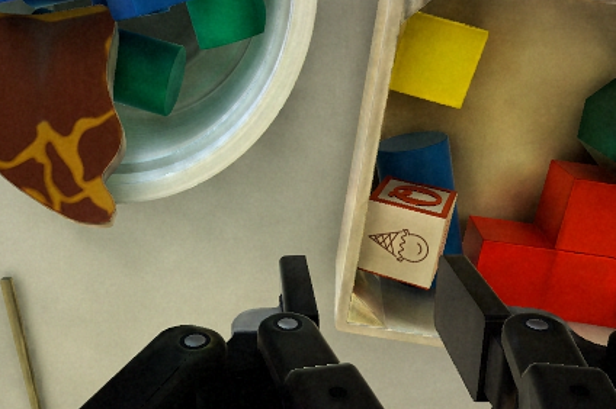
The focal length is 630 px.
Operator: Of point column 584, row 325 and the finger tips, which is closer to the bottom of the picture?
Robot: point column 584, row 325
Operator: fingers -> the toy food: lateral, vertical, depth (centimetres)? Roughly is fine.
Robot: left by 11 cm, up by 3 cm and forward by 6 cm
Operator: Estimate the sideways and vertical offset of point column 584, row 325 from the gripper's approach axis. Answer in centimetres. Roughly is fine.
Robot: right by 10 cm and down by 5 cm
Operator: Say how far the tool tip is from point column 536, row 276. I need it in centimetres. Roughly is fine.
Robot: about 11 cm
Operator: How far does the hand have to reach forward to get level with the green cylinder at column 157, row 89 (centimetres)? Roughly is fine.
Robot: about 9 cm
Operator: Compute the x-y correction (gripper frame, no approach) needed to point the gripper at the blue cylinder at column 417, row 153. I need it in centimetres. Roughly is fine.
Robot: right by 3 cm and up by 2 cm
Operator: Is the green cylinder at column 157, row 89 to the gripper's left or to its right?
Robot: left
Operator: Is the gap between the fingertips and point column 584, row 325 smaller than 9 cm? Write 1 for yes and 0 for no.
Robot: 0
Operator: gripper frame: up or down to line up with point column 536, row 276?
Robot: down
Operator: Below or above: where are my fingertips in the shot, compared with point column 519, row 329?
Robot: above
